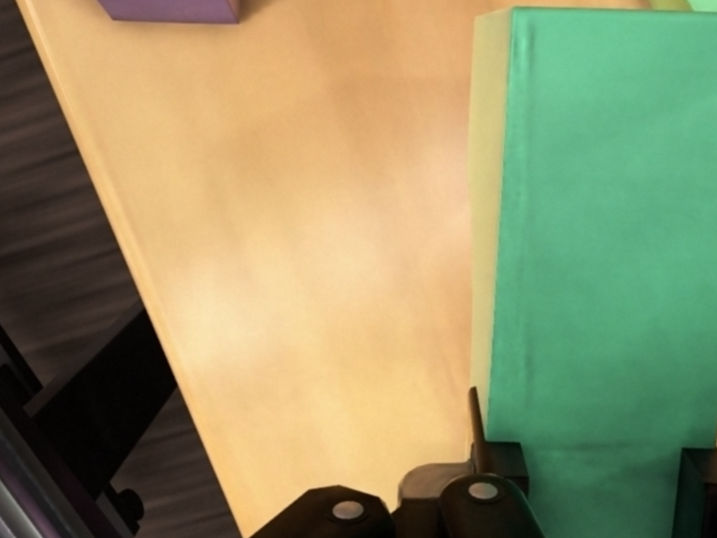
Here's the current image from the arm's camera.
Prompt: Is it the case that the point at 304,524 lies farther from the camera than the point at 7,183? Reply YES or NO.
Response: NO

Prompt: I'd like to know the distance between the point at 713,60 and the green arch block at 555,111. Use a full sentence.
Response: Taking depth into account, the point at 713,60 and the green arch block at 555,111 are 23 millimetres apart.

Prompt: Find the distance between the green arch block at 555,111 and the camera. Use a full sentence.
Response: Relative to the camera, the green arch block at 555,111 sits at a depth of 125 millimetres.

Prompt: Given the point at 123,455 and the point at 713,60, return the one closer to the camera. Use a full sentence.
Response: Looking at the point at 123,455 and the point at 713,60, the camera sits closer to the point at 713,60.

